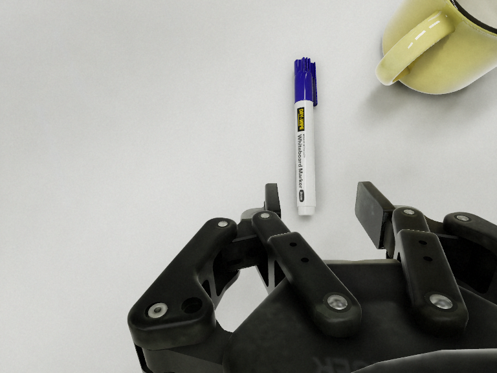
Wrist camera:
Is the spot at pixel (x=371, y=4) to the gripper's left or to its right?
Right
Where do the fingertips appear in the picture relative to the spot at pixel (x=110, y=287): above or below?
Above
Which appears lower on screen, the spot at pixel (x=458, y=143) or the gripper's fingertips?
The gripper's fingertips
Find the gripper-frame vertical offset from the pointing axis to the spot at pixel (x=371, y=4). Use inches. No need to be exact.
5 in up
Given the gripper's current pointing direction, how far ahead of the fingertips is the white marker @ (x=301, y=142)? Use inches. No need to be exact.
3 in
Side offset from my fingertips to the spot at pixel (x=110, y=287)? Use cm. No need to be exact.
15 cm left
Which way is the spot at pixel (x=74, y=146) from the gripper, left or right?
Left
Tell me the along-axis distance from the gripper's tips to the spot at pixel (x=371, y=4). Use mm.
152 mm
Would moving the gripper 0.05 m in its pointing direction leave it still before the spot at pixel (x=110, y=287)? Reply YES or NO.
NO
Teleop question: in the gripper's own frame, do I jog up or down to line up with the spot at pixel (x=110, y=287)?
Down
